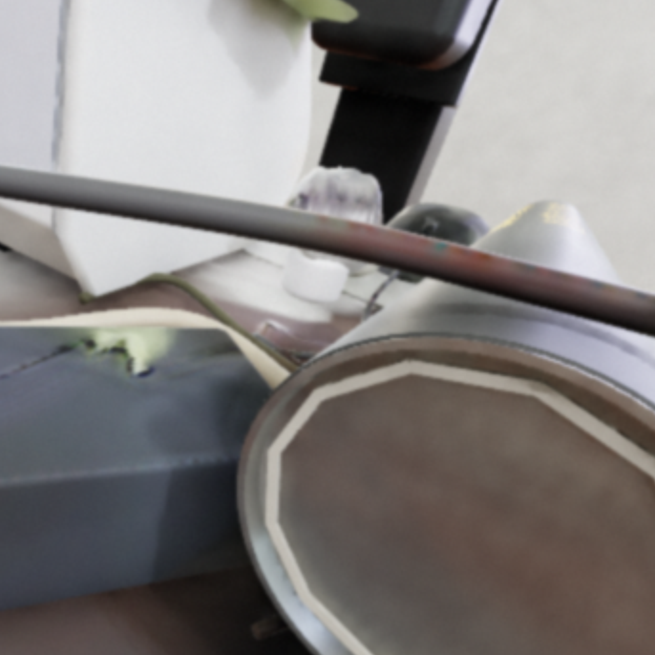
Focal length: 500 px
Please estimate how far the point at 230,42 lies from the power adapter near 46,445.
Answer: Roughly 0.173 m in a straight line.
Please estimate how far the point at 147,20 lies from the point at 455,266.
Answer: Roughly 0.136 m in a straight line.
Please estimate how far the point at 35,243 lies from the point at 428,117.
Answer: Roughly 0.709 m in a straight line.
Please estimate how far the point at 342,109 lies from the point at 167,270.
Answer: Roughly 0.675 m in a straight line.
Guess how far the power adapter near 46,445 is from the lens.
Answer: Depth: 0.064 m.
